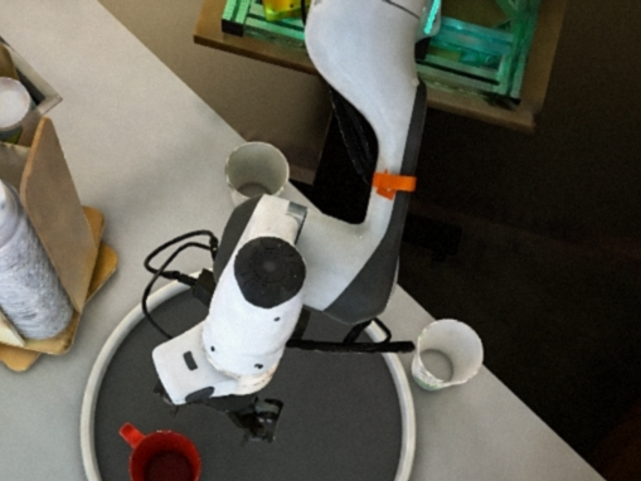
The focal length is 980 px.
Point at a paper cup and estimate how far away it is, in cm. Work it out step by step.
Location: (438, 349)
Edge pixels: (415, 354), (483, 354)
Span in the image = 483 - 415 = 68 px
Real span ≈ 9.2 cm
Depth = focal length · real span / span in the image = 980 · 9.2 / 68 = 132.6 cm
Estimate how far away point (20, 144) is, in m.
1.03
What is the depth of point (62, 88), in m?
1.50
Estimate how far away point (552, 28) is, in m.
1.69
